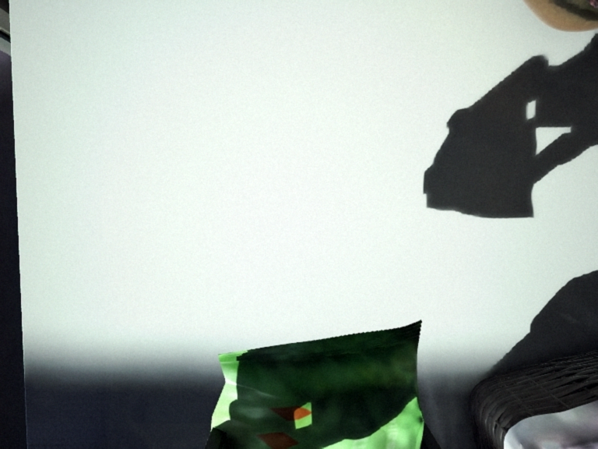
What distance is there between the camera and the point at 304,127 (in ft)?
0.773

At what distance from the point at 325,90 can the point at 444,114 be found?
0.113m

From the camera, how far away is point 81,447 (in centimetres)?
24.8

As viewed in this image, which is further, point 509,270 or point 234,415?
point 509,270

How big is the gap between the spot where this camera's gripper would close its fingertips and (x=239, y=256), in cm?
14.7

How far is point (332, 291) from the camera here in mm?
241

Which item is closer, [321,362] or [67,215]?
[321,362]

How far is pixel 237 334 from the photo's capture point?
243mm

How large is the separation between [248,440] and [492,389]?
240 mm

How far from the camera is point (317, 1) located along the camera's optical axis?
0.231 metres

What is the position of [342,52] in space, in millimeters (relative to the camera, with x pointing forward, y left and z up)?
(233, -40, 157)

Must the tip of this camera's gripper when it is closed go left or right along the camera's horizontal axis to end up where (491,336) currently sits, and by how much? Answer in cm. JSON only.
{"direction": "right", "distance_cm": 17.5}

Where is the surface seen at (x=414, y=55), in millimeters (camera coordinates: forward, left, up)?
(233, -106, 154)

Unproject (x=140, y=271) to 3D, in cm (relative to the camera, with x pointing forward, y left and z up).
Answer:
(24.1, 15.0, -4.5)

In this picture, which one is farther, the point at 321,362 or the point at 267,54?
the point at 267,54

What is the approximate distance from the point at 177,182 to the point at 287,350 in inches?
7.86

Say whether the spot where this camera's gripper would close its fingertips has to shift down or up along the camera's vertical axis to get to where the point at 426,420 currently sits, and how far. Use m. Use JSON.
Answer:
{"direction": "down", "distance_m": 0.094}

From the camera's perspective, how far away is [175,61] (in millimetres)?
234

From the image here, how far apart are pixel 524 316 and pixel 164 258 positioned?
346 mm

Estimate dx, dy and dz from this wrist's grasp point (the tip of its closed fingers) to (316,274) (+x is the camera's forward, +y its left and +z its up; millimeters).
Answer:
(114, -7, 48)

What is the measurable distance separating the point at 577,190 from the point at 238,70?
0.334m

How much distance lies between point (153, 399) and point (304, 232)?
219 mm

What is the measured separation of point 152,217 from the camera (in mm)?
239

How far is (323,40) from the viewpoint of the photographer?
0.232 metres

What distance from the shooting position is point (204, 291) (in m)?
0.242
